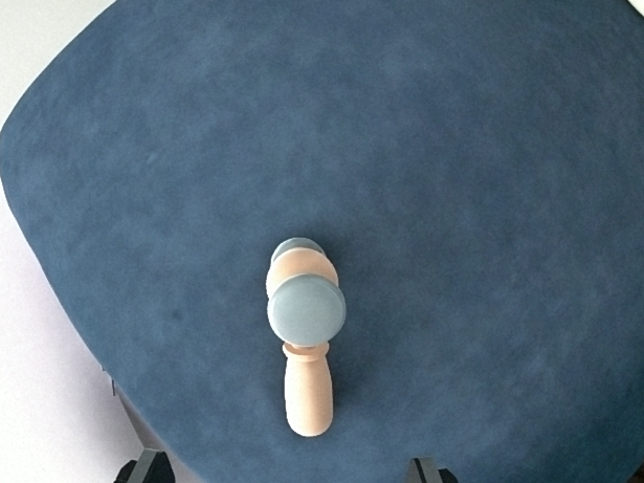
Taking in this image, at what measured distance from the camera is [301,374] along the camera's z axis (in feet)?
0.577

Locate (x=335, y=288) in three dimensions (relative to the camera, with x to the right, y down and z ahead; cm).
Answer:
(0.6, 1.9, 13.9)

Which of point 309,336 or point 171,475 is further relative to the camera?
point 309,336

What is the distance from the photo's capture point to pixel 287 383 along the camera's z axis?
0.182 m

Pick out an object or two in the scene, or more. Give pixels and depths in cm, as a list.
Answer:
- hammer (307, 312): 13.8 cm

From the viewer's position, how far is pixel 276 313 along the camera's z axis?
13.8 cm

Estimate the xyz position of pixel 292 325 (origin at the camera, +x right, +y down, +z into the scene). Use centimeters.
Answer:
(-1.2, 3.5, 13.9)

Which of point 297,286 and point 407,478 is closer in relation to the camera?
point 407,478

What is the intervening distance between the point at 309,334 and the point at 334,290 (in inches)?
0.86

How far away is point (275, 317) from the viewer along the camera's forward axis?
0.453 ft

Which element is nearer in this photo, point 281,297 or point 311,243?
point 281,297

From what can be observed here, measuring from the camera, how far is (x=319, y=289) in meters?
0.137

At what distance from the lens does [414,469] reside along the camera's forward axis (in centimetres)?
9.6

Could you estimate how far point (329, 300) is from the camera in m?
0.139

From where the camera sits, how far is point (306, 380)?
176 millimetres

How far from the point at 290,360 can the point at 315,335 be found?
0.155ft

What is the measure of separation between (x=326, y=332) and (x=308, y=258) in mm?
37
